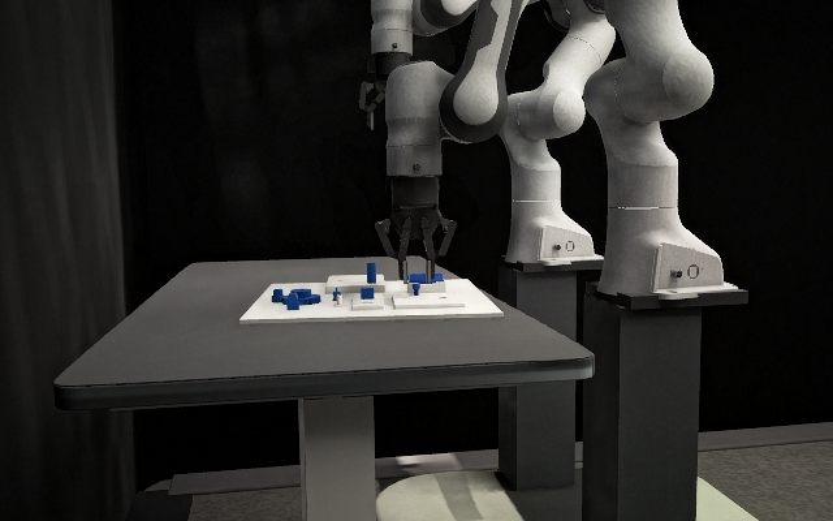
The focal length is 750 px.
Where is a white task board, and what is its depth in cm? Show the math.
Location: (388, 301)
Edge pixels: (256, 300), (484, 294)
Span in pixels = sqrt((484 - 256)^2 + (300 - 294)^2) = 228 px
Physical span: about 38.4 cm
Distance = focal length * physical span / span in pixels = 750 * 38.4 / 228 = 126.3 cm
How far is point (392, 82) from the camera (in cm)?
117.3
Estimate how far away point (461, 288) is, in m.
1.364
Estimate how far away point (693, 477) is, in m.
1.238
